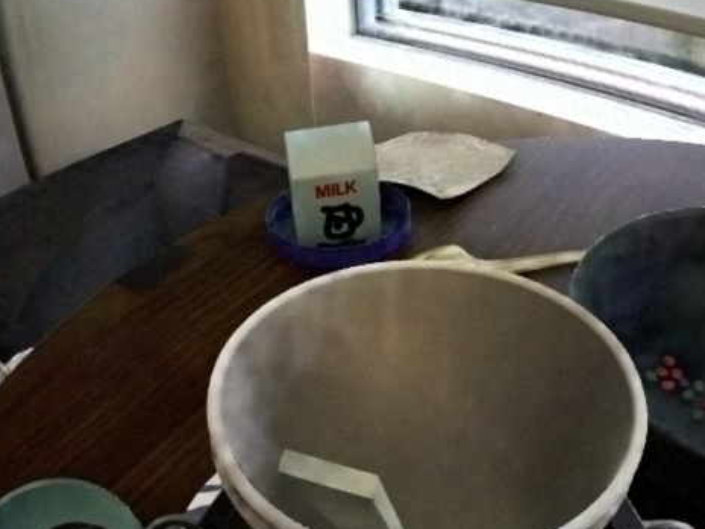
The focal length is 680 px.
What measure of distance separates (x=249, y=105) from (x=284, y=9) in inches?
12.82

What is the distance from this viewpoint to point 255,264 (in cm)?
41.8

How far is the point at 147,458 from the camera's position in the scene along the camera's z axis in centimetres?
29.4

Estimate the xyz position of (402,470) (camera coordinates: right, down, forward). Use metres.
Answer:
(0.014, 0.061, 0.198)

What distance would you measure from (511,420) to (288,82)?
4.804 ft

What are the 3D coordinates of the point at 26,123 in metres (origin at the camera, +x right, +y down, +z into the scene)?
(-0.729, -0.302, 1.384)

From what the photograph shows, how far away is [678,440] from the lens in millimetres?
192

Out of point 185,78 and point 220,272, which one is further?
point 185,78

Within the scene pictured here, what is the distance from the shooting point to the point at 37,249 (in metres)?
1.139

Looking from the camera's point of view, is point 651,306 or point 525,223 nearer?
point 651,306

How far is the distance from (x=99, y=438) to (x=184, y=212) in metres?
0.937

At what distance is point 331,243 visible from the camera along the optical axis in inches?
16.19

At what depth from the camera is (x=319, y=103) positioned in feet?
4.939

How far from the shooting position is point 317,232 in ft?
1.330

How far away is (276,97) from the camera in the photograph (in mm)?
1611

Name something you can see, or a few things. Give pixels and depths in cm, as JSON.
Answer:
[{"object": "off-white sheet", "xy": [428, 153], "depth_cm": 52.2}]

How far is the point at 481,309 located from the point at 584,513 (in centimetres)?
7.3

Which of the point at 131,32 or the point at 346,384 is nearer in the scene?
the point at 346,384
